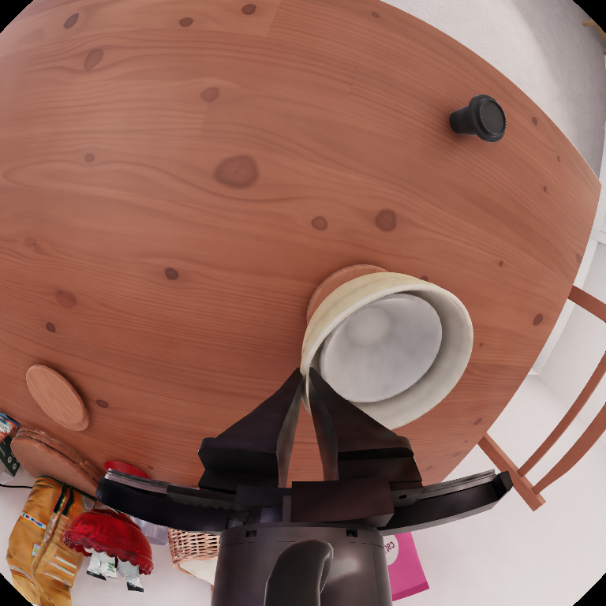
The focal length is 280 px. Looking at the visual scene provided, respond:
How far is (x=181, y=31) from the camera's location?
11.8cm

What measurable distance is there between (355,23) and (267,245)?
190 millimetres

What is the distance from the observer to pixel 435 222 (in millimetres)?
207

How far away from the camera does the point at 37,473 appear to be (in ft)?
0.847

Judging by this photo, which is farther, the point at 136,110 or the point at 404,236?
the point at 404,236

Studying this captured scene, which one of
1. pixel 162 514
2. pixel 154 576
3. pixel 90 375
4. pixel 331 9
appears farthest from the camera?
pixel 154 576

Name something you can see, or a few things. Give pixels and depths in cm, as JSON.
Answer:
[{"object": "dark grey container", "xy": [484, 111], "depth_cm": 13.2}, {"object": "round brown trivet", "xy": [35, 463], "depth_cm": 24.5}, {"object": "brown wicker basket", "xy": [200, 556], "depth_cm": 21.4}, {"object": "chair", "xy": [495, 456], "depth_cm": 44.8}, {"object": "wooden coaster", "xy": [61, 402], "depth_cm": 22.1}, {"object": "red glass footed bowl", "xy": [92, 528], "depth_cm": 17.5}]

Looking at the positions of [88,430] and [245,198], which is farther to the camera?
[88,430]

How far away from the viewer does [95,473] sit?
28.4 cm

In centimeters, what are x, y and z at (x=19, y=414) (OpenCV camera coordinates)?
(-42.5, 16.7, 23.8)

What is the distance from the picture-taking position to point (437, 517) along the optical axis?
7.4 centimetres

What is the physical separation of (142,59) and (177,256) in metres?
0.158

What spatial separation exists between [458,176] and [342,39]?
0.470 ft

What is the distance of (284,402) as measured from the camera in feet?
0.373

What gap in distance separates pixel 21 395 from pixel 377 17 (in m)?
0.565

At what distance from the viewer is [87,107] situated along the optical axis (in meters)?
0.129

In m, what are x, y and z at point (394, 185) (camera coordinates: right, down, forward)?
(0.069, -0.089, 0.191)

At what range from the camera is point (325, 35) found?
0.135m
